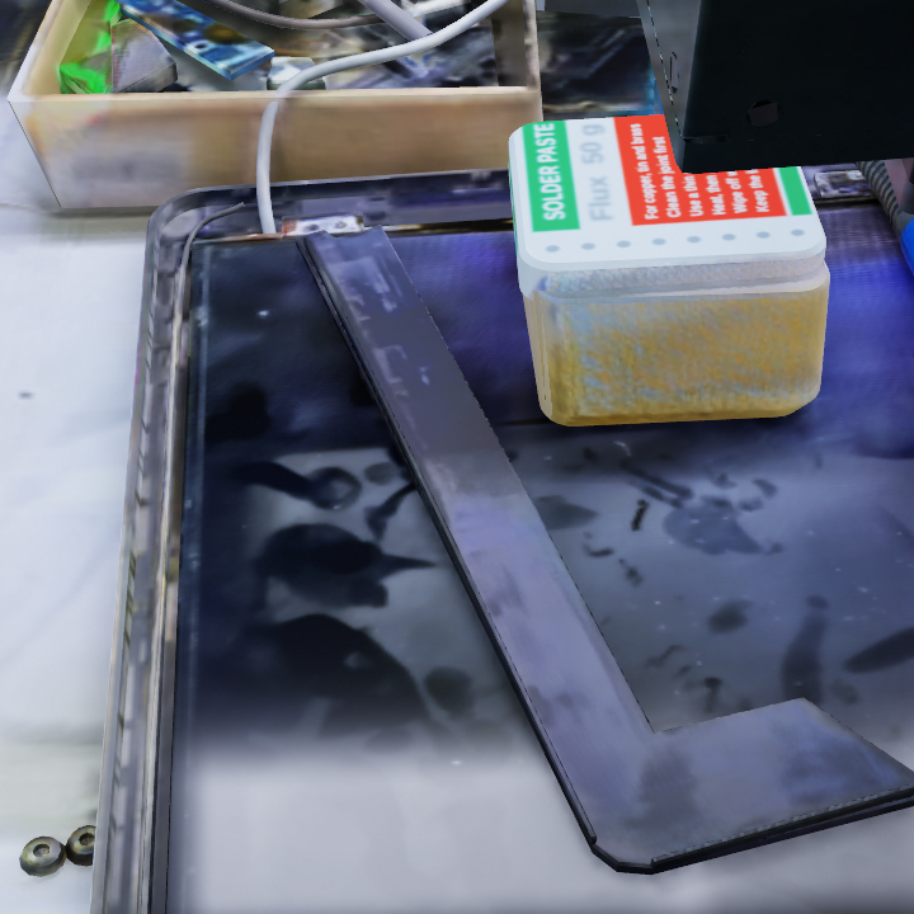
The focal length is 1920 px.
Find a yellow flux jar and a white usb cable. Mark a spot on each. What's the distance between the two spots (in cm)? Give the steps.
Yellow flux jar: pixel (630, 377), depth ≈ 33.9 cm
White usb cable: pixel (491, 8), depth ≈ 42.8 cm
Gap in the image plane ≈ 8.9 cm
Depth gap = 42.8 − 33.9 = 8.9 cm
Total distance = √(gap in the image plane² + depth gap²) = √(8.9² + 8.9²) = 12.6 cm
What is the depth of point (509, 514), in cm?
32.9
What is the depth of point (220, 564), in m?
0.326
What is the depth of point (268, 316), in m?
0.377
